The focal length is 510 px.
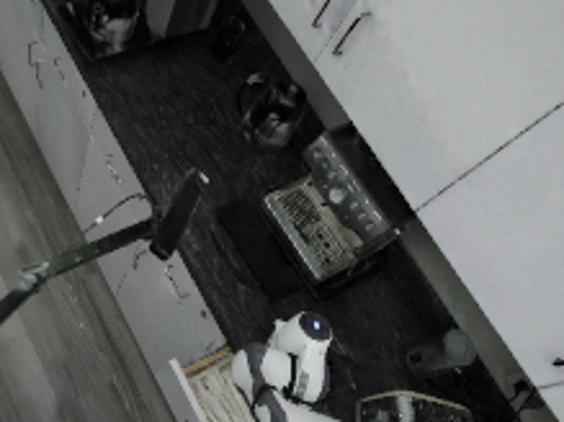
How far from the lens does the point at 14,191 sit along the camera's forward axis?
2.104 m

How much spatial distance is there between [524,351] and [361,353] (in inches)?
19.57

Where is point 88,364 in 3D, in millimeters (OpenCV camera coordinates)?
(-783, 621, 1882)

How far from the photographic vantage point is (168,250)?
77.9 centimetres

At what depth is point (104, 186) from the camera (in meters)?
1.704

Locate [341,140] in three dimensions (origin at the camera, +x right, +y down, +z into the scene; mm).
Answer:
(130, -165, 1335)

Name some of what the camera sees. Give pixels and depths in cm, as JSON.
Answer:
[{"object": "metal coffee machine component", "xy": [328, 266], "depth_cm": 147.2}, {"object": "silver espresso machine", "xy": [346, 196], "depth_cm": 130.2}]

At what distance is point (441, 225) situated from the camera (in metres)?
1.109

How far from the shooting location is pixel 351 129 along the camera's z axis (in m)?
1.372

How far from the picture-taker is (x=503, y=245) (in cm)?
102.6

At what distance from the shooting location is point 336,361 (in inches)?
55.49

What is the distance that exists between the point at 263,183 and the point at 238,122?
238mm

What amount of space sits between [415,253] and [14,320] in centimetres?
149.6

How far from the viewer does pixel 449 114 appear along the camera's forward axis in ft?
3.410

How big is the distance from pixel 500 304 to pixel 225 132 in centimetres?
95.3
